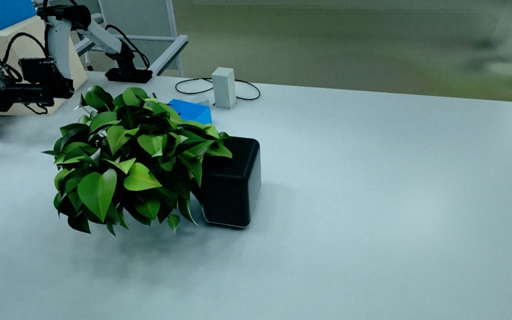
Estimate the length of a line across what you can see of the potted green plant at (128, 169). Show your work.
Physical size ≈ 26.4 cm
Endpoints: (101, 223), (163, 103)
Size in pixels = √((163 − 101)² + (223 − 103)²) = 135 px
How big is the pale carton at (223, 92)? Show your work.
Physical size ≈ 14.6 cm
Endpoints: (222, 67), (225, 108)
Size in pixels = √((225 − 222)² + (108 − 67)²) = 41 px
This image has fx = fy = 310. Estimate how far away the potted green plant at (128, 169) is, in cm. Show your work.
Depth = focal length × physical size / size in pixels = 310 × 26.4 / 135 = 60.6 cm
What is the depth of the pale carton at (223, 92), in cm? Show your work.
Depth = focal length × physical size / size in pixels = 310 × 14.6 / 41 = 110.4 cm
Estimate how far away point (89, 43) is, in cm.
190.0
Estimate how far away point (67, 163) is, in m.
0.642
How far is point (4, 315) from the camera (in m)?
0.626
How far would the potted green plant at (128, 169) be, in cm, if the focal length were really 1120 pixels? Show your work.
Depth = focal length × physical size / size in pixels = 1120 × 26.4 / 135 = 219.0 cm
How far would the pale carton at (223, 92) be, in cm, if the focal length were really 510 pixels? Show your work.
Depth = focal length × physical size / size in pixels = 510 × 14.6 / 41 = 181.6 cm
